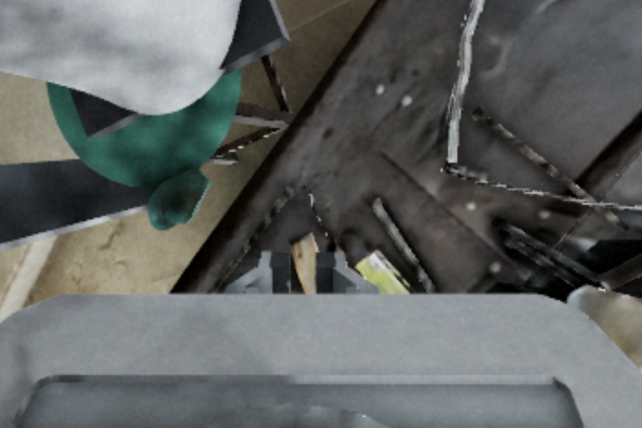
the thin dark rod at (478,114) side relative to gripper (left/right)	Right
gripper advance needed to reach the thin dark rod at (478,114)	1.6 inches
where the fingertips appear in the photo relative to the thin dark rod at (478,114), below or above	Below
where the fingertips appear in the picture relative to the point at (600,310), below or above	Above
